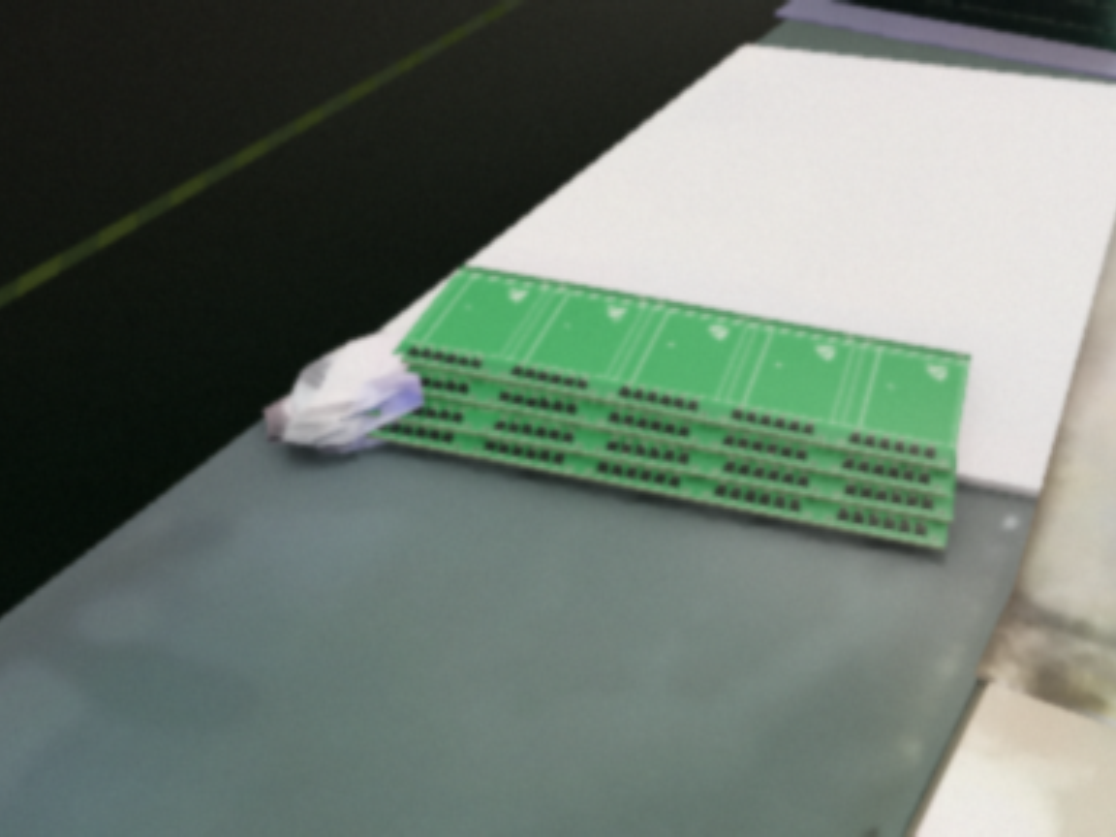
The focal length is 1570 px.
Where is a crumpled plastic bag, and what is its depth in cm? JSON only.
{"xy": [341, 405], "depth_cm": 53.9}
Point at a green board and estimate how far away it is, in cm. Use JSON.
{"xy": [748, 498], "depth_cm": 50.3}
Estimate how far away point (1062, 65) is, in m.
0.866
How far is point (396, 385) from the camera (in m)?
0.546
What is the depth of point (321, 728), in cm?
42.3
